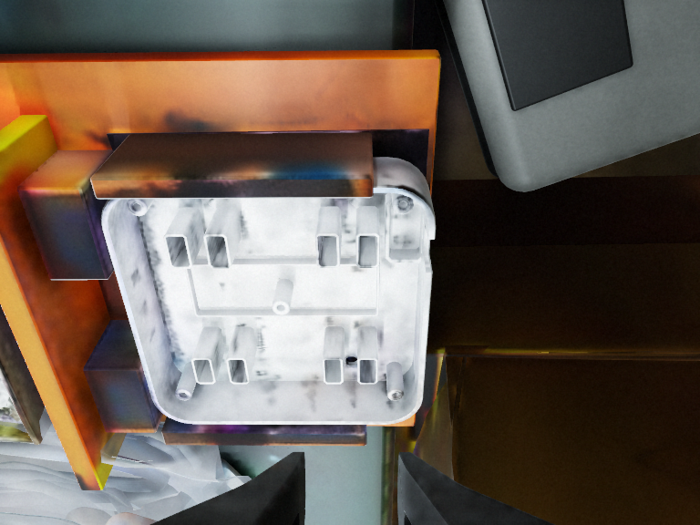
If you stretched a string from the point at (420, 395) straight to the point at (495, 87), how long would it be, in mm?
Answer:
approx. 596 mm
Need the closer of the point at (101, 11) and the point at (675, 292) to the camera.
Answer:
the point at (101, 11)
depth check: the point at (183, 304) vs the point at (495, 87), which is farther
Answer:
the point at (495, 87)
Which has the lower depth value, the point at (629, 211) or the point at (420, 395)?
Answer:
the point at (420, 395)
Distance between the point at (675, 292) and the point at (629, 211) please
Answer in mm.
Answer:
approx. 228 mm
How far into the scene is the point at (527, 309), counting from the camera, in mm?
Answer:
approx. 695 mm
